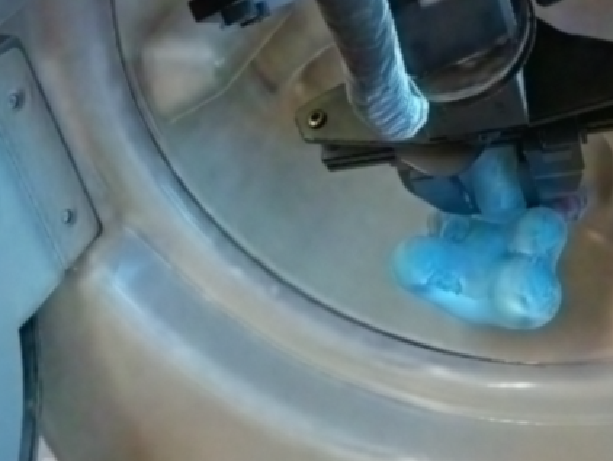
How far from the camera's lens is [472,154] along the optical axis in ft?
1.072

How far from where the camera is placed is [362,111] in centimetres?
15.4

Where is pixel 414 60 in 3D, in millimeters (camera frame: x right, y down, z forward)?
(25, -39, 270)

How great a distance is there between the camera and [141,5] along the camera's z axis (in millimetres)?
380

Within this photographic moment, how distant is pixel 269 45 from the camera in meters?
0.441

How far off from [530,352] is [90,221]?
0.158m

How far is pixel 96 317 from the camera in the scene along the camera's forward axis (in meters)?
0.396

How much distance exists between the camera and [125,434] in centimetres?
43.5

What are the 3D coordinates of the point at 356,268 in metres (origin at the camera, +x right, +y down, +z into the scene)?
(0.019, 0.014, 0.434)

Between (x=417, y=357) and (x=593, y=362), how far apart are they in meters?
0.060

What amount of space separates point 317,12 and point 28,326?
0.154 metres

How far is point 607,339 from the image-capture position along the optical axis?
1.314ft

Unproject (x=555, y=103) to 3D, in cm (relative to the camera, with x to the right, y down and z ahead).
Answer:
(6.7, -3.4, 31.4)

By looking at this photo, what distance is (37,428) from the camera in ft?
1.231

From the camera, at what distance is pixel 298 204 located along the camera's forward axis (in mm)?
439
